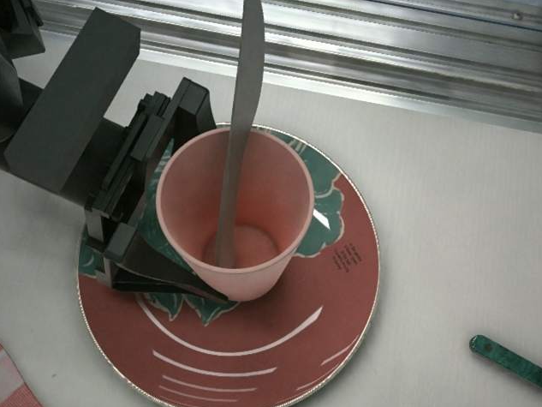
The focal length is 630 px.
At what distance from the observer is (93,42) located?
314 mm

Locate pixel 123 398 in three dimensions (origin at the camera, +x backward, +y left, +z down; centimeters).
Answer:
(-43.6, 10.2, 13.5)

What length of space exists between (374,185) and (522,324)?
149 mm

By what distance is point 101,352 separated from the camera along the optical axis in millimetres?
422

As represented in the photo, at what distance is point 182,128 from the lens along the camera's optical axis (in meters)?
0.389

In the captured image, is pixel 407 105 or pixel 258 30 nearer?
pixel 258 30

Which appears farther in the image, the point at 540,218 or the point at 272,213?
the point at 540,218

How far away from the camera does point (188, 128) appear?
386 millimetres

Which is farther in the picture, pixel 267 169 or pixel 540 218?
pixel 540 218

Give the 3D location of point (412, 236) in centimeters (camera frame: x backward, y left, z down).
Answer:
(-48.3, -10.8, 2.5)

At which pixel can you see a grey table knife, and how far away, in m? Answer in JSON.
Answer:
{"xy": [249, 29], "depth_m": 0.300}

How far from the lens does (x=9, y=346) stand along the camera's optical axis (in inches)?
17.57

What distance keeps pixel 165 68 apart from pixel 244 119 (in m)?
0.209

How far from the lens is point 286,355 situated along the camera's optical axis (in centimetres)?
43.8

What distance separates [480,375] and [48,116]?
0.338m

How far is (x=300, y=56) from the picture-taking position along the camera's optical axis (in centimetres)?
54.9

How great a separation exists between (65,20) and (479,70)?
0.365 metres

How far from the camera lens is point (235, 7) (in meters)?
0.553
